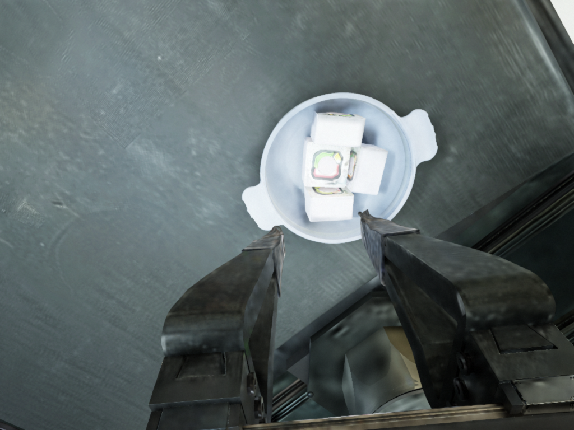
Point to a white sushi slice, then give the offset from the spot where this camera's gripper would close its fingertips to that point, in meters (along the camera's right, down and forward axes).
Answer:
[333, 126], offset (0.019, -0.072, 0.088)

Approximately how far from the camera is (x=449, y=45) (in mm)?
261

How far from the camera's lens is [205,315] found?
77 millimetres

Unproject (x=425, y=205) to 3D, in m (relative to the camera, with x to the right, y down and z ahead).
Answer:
(0.138, -0.010, 0.317)

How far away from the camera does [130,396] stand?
15.78 inches

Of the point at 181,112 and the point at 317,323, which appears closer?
the point at 181,112

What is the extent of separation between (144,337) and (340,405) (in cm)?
24.7

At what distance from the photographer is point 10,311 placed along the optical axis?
1.120 ft

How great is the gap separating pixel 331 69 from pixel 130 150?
7.36 inches

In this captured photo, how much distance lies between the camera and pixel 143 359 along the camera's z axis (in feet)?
1.239

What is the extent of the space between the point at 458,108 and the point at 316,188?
0.473 feet

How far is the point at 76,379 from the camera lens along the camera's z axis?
0.385 m

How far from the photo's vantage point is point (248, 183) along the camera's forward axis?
0.980 ft

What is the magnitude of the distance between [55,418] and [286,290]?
35.4 cm

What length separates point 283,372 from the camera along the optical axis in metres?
0.399

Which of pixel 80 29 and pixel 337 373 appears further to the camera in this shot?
pixel 337 373

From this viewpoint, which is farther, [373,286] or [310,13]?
[373,286]

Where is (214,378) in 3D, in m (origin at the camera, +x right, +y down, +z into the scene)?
(-0.016, 0.036, 0.070)
